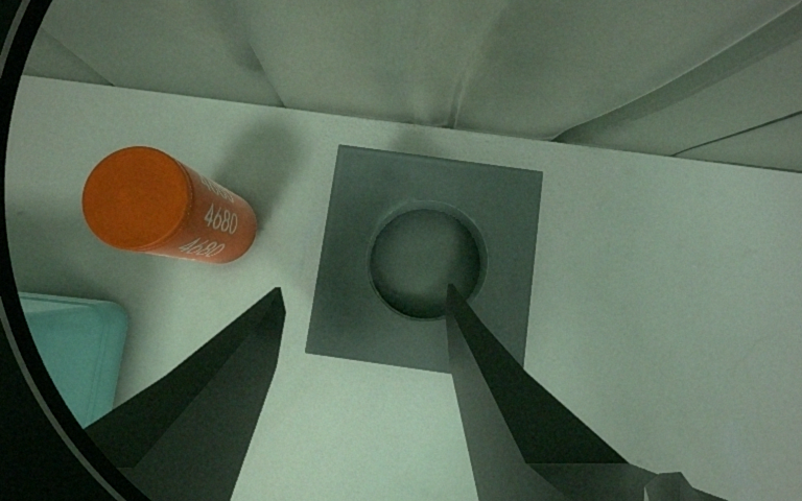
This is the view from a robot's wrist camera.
Right now, the orange cylinder is 10.8 centimeters from the gripper tips.
Compared with the jaws, the spot at x=14, y=222 is off to the left.
To line up with the spot at x=23, y=300, the gripper must shift left.
